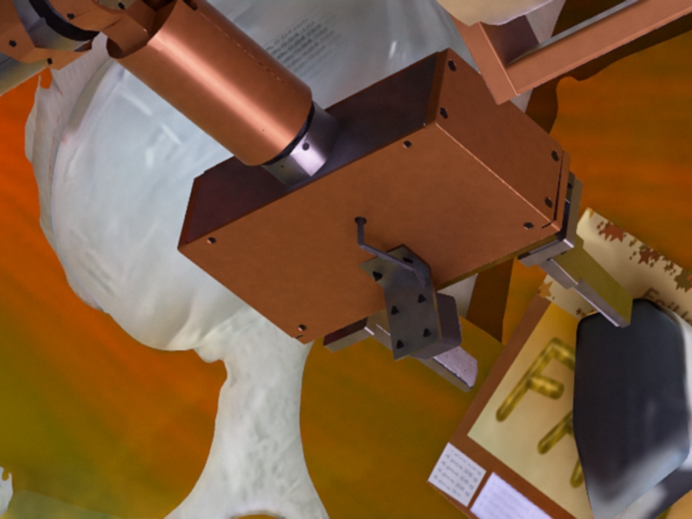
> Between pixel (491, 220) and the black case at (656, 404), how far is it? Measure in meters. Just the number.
0.15
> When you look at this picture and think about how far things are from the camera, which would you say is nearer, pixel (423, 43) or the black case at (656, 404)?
black case at (656, 404)
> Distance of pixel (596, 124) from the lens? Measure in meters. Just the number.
1.40
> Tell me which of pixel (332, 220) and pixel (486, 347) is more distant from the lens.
pixel (486, 347)
